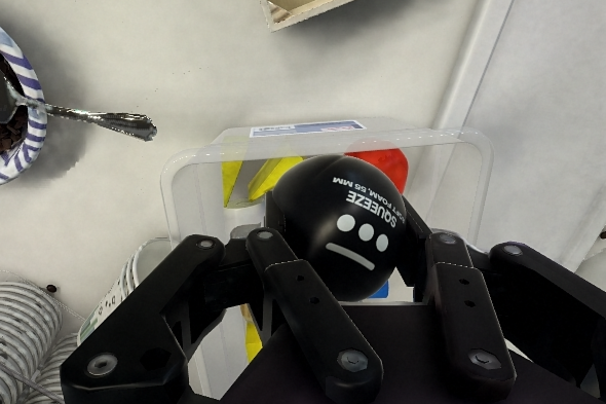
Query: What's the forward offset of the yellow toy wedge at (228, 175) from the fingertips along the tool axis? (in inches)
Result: 6.2
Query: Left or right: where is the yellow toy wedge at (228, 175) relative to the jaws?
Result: left
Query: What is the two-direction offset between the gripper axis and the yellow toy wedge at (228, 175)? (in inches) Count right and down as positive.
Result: -2.3, 1.7
